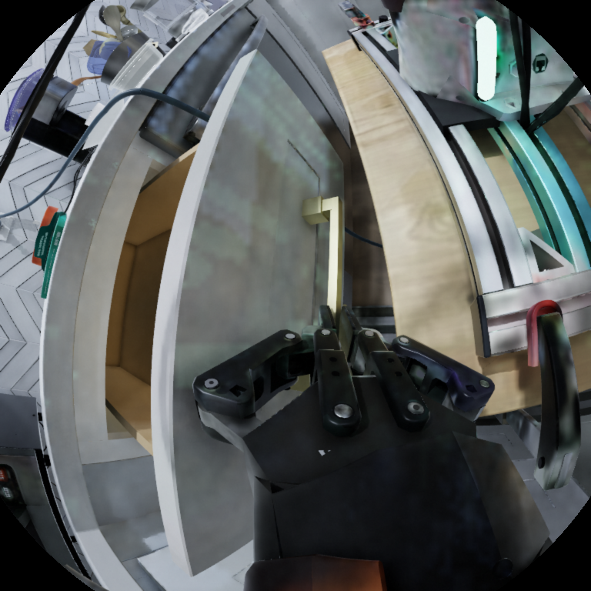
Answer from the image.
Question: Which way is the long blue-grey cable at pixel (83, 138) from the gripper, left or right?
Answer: left

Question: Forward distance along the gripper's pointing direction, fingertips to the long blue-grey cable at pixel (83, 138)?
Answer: about 107 millimetres

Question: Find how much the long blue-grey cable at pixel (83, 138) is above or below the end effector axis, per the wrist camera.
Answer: 205 millimetres up

